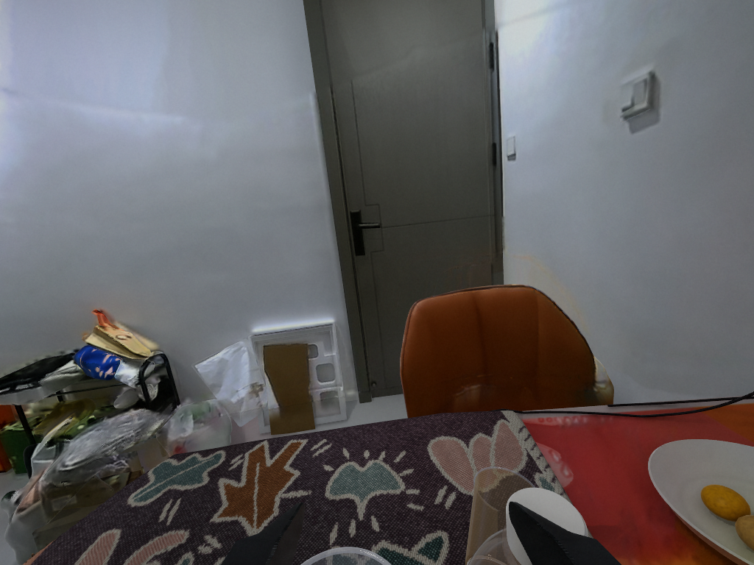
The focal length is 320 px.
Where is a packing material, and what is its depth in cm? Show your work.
Position in the image: (291, 394)
Edges: (290, 329), (304, 430)
Size in pixels = √((304 − 290)² + (430 − 329)²) = 102 px
Physical size ≈ 51.6 cm
Distance from the camera = focal length × physical size ÷ size in pixels = 320 × 51.6 ÷ 102 = 161.9 cm
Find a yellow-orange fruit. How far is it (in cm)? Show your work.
Position in the image: (730, 507)
Edges: (719, 516), (732, 489)
Size in pixels = √((732 − 719)² + (516 − 489)²) = 30 px
Physical size ≈ 3.4 cm
Distance from the camera = focal length × physical size ÷ size in pixels = 320 × 3.4 ÷ 30 = 36.3 cm
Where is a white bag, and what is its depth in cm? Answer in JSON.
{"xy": [238, 365], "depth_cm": 154.2}
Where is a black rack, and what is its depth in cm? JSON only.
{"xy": [157, 406], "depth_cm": 156.4}
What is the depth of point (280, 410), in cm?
164.6
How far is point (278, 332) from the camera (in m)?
1.685
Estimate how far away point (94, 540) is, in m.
0.412
